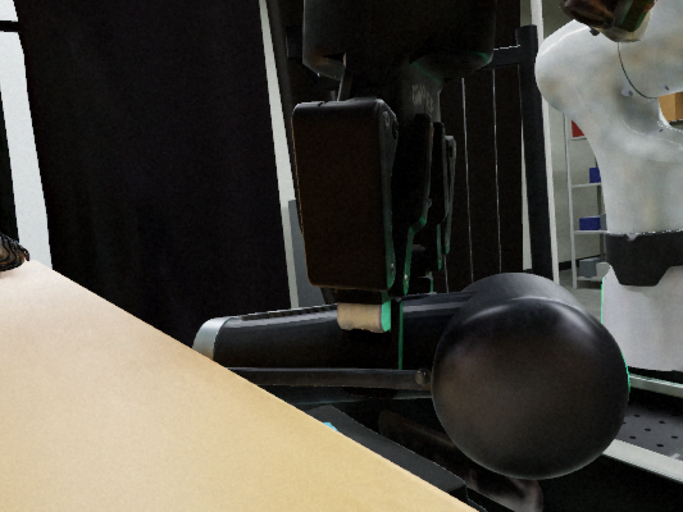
How far away does the point at (155, 58) sit from the point where this was shot?
Answer: Approximately 1.37 m
What distance separates the point at (196, 231) from the camera?
Answer: Approximately 1.45 m
Tell me the distance from the camera to the point at (119, 296).
Answer: Approximately 1.39 m
What's the camera depth reading for the point at (55, 310)?
Answer: Approximately 0.33 m
Check: the point at (410, 400) nearer than 0.9 m to camera?
Answer: Yes
How much farther off is the point at (37, 85) than the point at (390, 214)?
Answer: Approximately 1.05 m
What's the spatial distance between the point at (155, 58) and the point at (55, 310)?
Answer: Approximately 1.18 m
